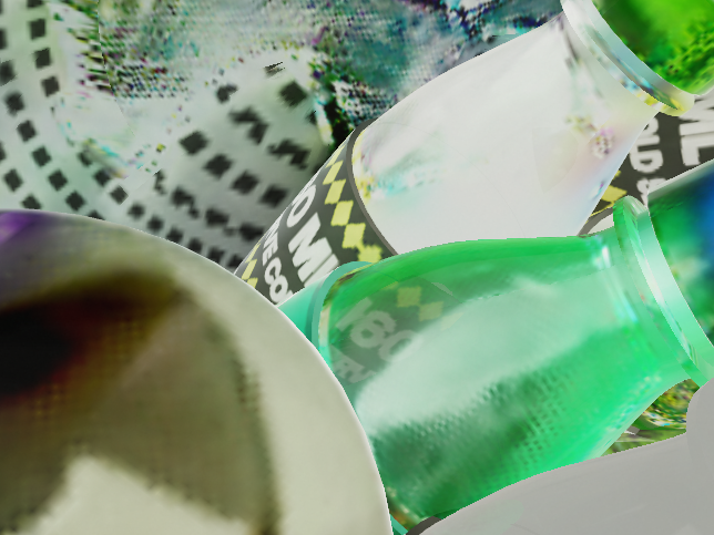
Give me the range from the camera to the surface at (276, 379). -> About 77 mm.
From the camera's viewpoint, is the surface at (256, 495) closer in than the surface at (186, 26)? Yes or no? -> Yes
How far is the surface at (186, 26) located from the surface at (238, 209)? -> About 52 mm.
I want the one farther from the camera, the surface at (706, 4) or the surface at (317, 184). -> The more distant is the surface at (317, 184).
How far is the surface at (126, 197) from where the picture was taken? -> 204 mm.
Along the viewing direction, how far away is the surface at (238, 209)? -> Around 221 mm.
